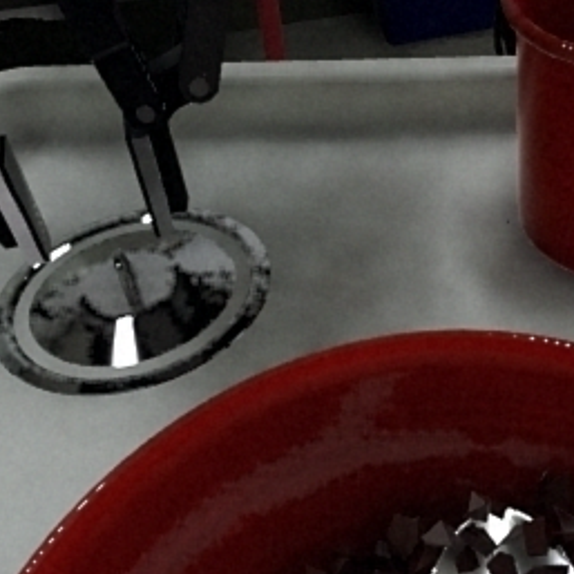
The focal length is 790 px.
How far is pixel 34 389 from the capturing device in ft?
0.90

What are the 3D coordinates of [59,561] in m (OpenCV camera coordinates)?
(-0.041, 0.051, 0.149)

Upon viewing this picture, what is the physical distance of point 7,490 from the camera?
245 millimetres

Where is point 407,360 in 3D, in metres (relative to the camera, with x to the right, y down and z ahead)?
(0.026, 0.016, 0.171)

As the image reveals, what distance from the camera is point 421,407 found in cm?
17.4

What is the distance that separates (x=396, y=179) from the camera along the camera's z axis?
0.33m

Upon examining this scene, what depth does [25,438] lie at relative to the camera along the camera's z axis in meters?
0.26

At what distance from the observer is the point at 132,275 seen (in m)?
0.30

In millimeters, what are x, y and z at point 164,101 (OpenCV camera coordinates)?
(-35, -55, 273)

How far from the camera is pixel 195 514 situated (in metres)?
0.17

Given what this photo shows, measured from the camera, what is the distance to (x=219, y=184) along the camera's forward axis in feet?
1.14

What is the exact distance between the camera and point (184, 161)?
36.4 centimetres
